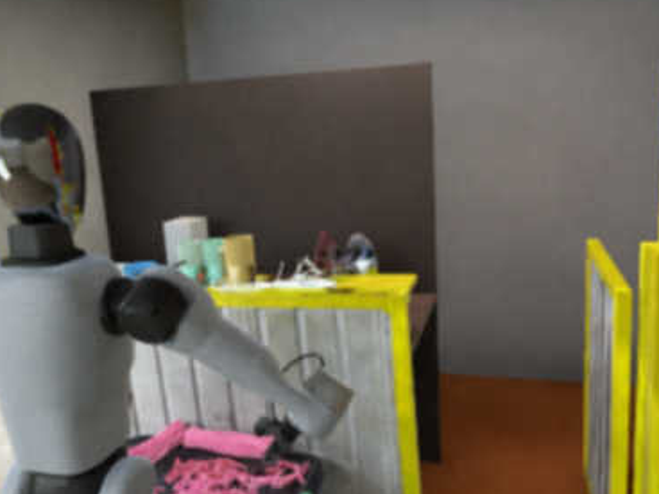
closer to camera (the spot at pixel <520, 476> vs the spot at pixel <518, 169>) - the spot at pixel <520, 476>
farther from camera (the spot at pixel <179, 140> vs the tan cylindrical container at <242, 258>) - the spot at pixel <179, 140>
the spot at pixel <128, 480> range from camera - 1.16 m
distance from camera to the spot at pixel <88, 131> - 2.54 m
camera range to the spot at pixel <249, 176> - 2.42 m
camera range to the spot at pixel <206, 111> - 2.41 m
